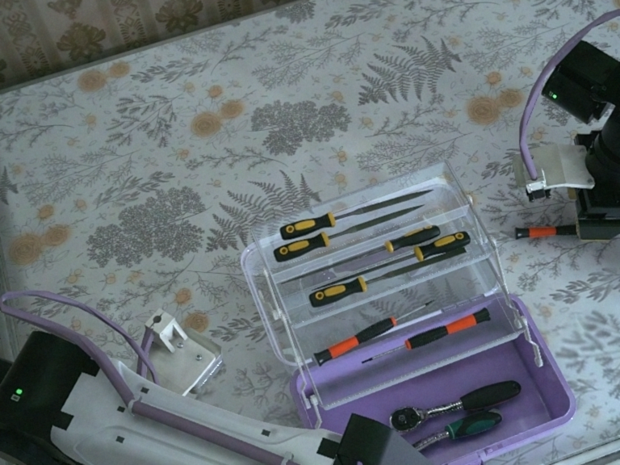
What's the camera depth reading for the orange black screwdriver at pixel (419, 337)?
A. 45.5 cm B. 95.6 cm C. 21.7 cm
B.
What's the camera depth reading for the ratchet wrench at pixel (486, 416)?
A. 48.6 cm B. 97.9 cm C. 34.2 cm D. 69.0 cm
B.
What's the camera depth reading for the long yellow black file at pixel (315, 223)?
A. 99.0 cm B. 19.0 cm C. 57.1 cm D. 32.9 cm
A.
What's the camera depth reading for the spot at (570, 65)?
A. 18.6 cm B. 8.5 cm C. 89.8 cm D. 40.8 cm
C.
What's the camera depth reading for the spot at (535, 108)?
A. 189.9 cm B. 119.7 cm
B.
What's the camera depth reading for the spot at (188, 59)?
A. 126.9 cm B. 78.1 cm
A.
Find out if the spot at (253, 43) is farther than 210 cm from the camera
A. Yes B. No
B.
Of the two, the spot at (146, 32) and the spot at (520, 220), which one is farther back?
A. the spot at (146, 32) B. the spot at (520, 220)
A.
